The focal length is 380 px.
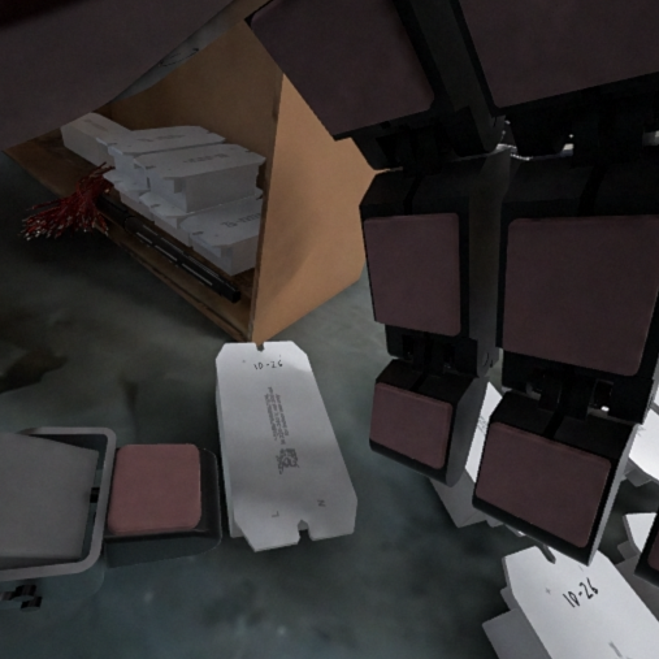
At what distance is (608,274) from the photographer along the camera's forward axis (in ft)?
0.24

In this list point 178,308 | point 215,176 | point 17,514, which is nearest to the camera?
point 17,514

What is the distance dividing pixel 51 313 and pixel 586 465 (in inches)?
8.70

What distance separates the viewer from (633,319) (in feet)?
0.24

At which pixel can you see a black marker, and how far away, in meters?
(183, 256), 0.219 meters

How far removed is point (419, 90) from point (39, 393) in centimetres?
16.9

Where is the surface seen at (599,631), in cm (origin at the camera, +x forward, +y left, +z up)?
(10.7, -7.3, -8.4)

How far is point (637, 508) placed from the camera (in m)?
0.17

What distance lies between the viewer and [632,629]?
10.9 cm

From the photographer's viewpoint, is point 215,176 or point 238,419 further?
point 215,176

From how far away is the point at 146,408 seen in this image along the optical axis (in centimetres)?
15.0

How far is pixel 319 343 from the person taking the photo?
20.8 cm

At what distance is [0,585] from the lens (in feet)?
0.21

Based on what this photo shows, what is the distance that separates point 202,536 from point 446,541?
96 millimetres

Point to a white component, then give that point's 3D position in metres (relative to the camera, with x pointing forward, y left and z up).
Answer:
[302,473], at (0.120, 0.010, -0.048)

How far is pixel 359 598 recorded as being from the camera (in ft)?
0.38

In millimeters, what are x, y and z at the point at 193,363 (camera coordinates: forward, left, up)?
(176, 68, -17)

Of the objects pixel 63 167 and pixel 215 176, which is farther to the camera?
pixel 63 167

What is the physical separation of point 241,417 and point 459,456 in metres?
0.07
